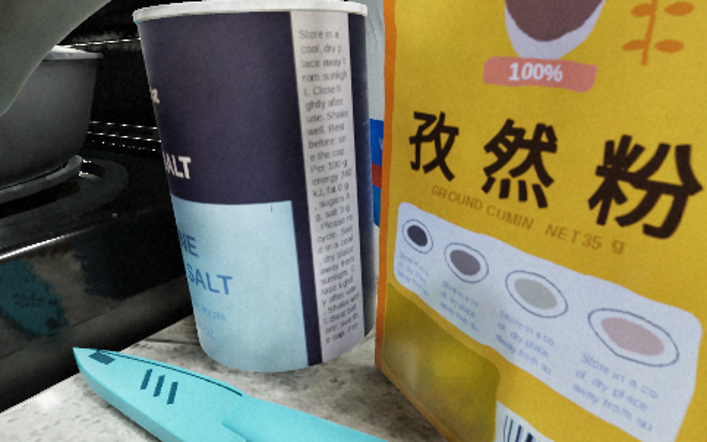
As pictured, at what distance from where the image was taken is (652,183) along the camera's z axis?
86 mm

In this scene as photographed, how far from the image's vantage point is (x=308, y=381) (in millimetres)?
179

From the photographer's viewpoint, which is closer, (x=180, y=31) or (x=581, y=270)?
(x=581, y=270)

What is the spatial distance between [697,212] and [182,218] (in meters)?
0.161

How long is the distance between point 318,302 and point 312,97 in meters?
0.078

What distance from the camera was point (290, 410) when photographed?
0.487 ft

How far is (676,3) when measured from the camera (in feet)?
0.264

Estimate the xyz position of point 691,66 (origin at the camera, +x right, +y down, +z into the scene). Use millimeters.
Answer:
(62, -28, 79)

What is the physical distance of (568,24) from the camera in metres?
0.096

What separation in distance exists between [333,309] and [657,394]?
0.388 feet

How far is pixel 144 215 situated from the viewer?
0.712 feet

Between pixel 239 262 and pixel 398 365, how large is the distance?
0.070 metres

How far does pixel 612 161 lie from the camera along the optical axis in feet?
0.300

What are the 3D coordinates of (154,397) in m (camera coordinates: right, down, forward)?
(-0.070, 0.062, 0.164)

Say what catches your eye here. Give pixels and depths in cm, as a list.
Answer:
- salt container [303, 274]: 17.3 cm
- teal knife [186, 413]: 15.5 cm

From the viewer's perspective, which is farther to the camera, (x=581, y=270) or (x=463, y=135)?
(x=463, y=135)

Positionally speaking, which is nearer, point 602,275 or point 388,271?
point 602,275

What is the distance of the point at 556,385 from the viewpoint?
0.342ft
